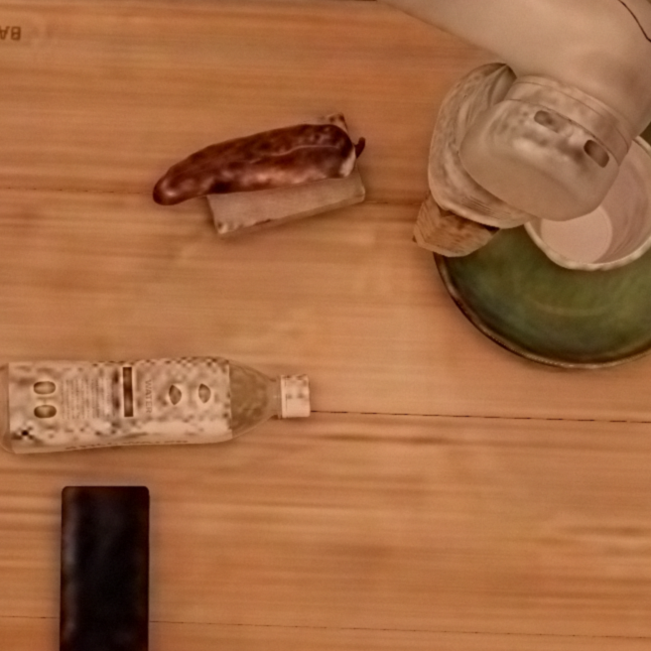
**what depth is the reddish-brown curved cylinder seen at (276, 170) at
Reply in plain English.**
Approximately 2.03 metres.

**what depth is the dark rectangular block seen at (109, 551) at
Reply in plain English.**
Approximately 2.00 metres.

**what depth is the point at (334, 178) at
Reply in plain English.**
Approximately 2.04 metres.

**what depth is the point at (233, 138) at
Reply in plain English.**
Approximately 2.04 metres.

